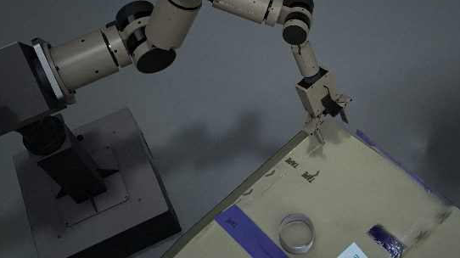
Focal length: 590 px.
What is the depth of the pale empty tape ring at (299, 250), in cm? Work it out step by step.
Physical size ~ 9.6 cm
Opposite edges: (297, 213), (297, 254)
Size in pixels = 254 - 213 = 41 px
Distance = focal length * physical size / size in pixels = 590 * 9.6 / 41 = 138.1 cm
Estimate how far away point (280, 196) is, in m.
1.49
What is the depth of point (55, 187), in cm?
225.1
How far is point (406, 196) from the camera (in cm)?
145.7
